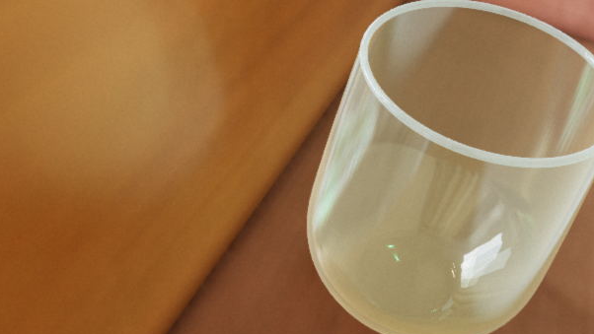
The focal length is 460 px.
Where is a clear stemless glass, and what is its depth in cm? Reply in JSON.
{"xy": [473, 233], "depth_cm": 11.5}
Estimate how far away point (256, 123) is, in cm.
18.4
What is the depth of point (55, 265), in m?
0.11
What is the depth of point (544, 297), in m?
0.21
